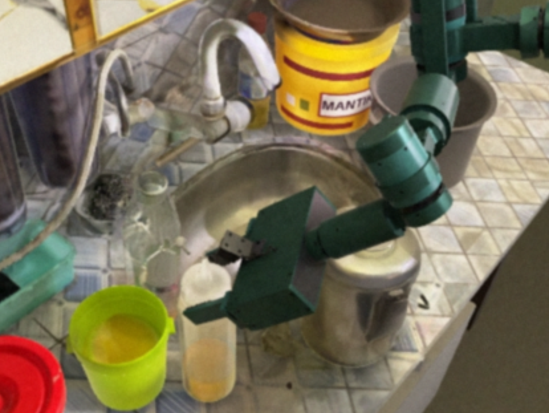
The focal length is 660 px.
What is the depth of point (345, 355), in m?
0.94
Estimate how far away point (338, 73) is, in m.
1.22
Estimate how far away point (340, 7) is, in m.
1.28
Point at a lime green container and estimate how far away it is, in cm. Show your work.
Location: (130, 315)
Edges: (93, 294), (159, 393)
Size in the image = √((159 - 93)² + (393 - 294)²) = 119 px
Real size ≈ 16.3 cm
Depth = focal length · real size / size in the image = 660 · 16.3 / 119 = 90.4 cm
